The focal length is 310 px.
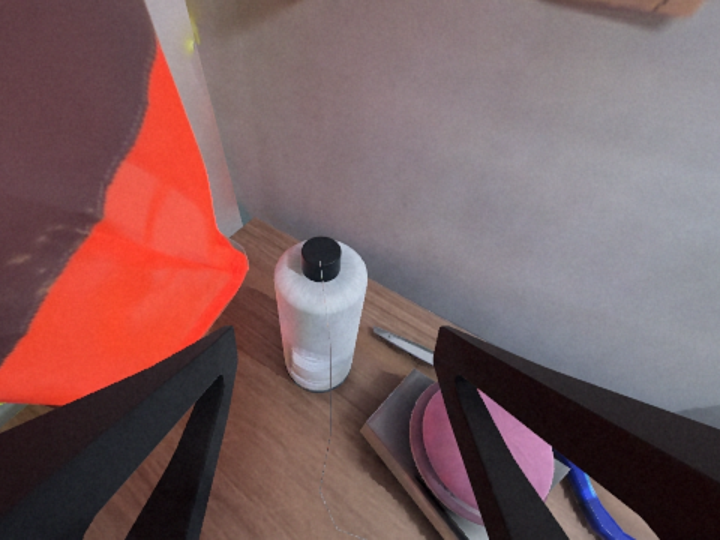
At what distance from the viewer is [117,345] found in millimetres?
134

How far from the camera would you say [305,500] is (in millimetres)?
179

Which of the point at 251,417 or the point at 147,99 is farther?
the point at 251,417

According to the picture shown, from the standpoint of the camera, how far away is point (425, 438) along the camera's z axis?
0.526 ft

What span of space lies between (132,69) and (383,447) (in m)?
0.209

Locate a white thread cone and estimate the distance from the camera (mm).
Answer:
(315, 345), 157 mm

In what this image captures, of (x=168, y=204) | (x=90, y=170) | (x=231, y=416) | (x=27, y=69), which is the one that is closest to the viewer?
(x=27, y=69)

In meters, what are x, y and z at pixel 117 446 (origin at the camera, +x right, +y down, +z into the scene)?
(-0.033, 0.024, 0.036)

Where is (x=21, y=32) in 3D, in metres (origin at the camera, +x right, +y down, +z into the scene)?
(-0.079, -0.055, 0.060)

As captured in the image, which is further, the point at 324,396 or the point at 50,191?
the point at 324,396

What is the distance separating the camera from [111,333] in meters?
0.125

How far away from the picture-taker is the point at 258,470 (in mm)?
183

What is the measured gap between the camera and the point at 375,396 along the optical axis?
222 millimetres

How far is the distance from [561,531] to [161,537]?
81 millimetres

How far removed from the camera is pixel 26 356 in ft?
0.317

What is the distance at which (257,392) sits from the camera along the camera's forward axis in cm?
21.0

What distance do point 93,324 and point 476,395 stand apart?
0.476ft

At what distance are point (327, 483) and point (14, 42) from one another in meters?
0.231
